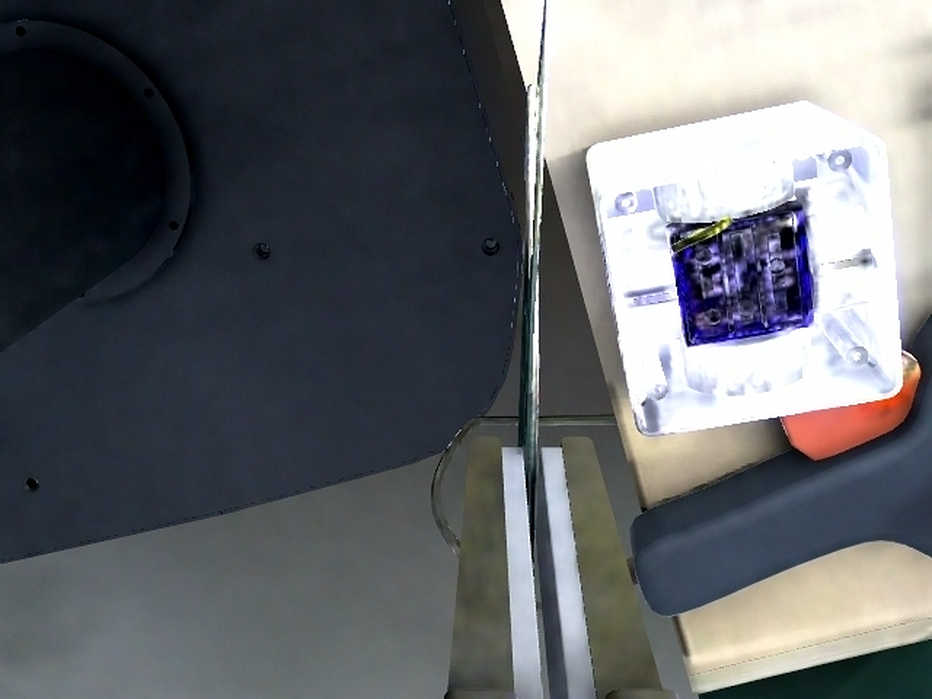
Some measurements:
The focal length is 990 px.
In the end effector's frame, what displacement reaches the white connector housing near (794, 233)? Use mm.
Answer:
85 to the right; 25 down; 148 forward
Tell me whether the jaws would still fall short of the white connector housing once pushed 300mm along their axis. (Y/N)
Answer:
N
